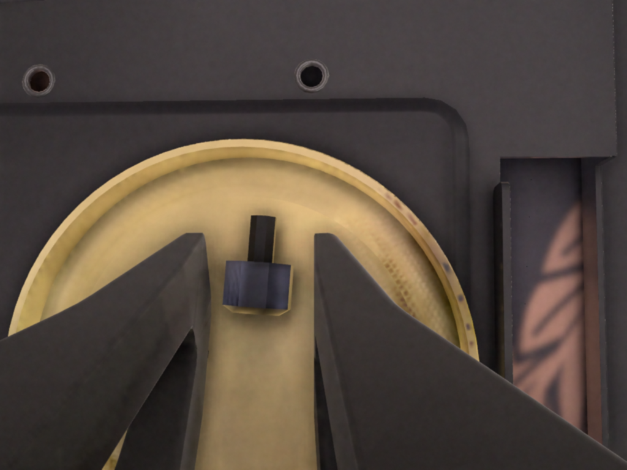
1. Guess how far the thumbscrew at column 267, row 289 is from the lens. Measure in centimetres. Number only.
10.5
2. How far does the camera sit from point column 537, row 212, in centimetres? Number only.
13.3
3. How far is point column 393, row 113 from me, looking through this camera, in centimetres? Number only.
11.7
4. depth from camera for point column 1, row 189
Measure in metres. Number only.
0.121
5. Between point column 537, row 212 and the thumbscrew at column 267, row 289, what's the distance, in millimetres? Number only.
56
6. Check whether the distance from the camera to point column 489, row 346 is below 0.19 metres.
yep
